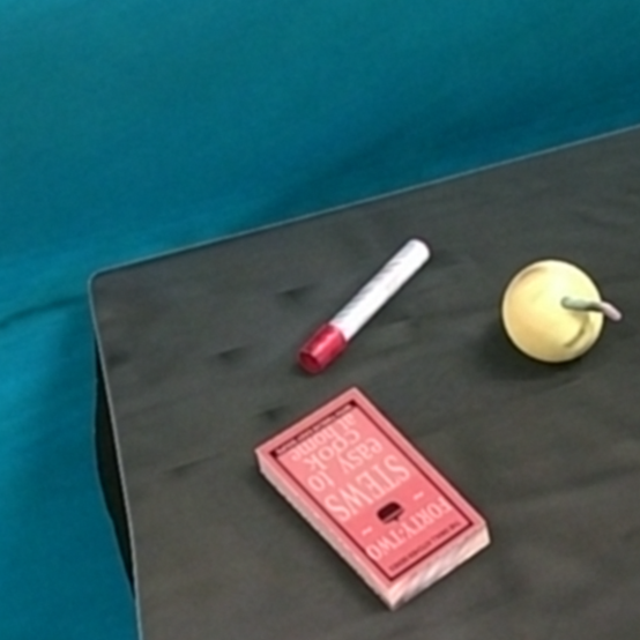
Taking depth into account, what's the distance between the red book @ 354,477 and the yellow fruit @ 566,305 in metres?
About 0.18 m
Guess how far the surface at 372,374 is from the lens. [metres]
About 1.60 m
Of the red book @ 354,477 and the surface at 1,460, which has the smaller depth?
The red book @ 354,477
